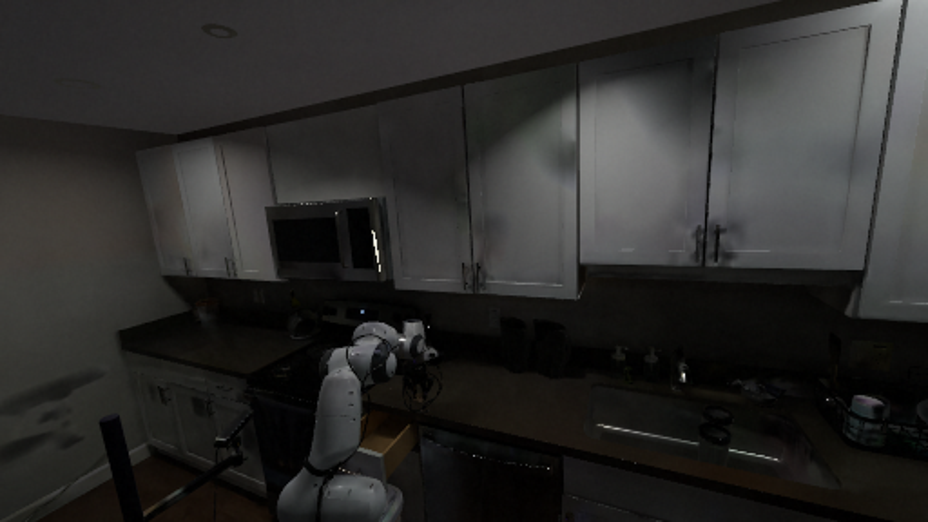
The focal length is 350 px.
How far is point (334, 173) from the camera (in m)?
1.894
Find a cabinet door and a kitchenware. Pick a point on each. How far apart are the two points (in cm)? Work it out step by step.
Cabinet door: pixel (441, 220), depth ≈ 167.2 cm
Kitchenware: pixel (898, 428), depth ≈ 125.0 cm
Difference in the image plane ≈ 181.4 cm
Depth difference = 167.2 − 125.0 = 42.2 cm
Straight-line distance = √(difference in the image plane² + depth difference²) = √(181.4² + 42.2²) = 186.2 cm
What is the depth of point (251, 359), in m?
2.164
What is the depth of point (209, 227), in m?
2.410
